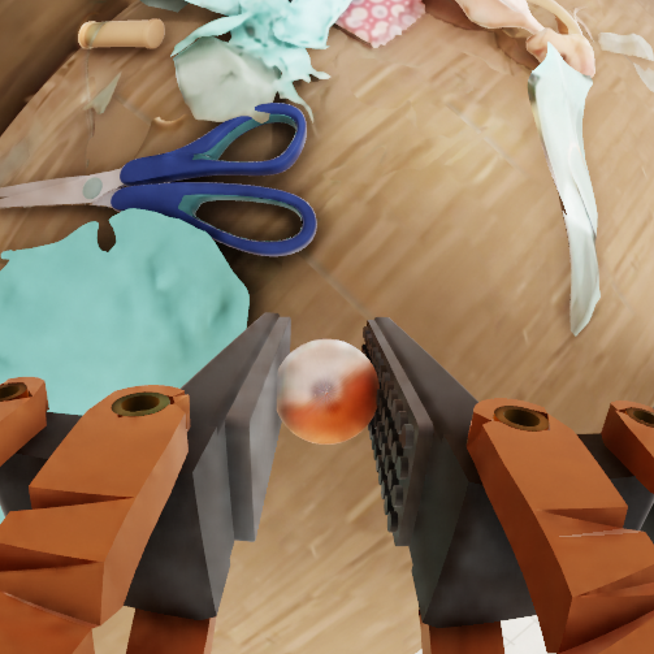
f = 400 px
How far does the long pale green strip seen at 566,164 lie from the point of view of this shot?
16.8 cm
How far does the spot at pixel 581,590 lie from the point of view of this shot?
1.5 cm
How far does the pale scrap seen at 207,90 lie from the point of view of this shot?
17.9 cm
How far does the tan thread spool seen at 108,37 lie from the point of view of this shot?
18.3 cm
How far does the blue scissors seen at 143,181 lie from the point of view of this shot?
18.3 cm
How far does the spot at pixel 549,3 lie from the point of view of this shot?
18.7 cm
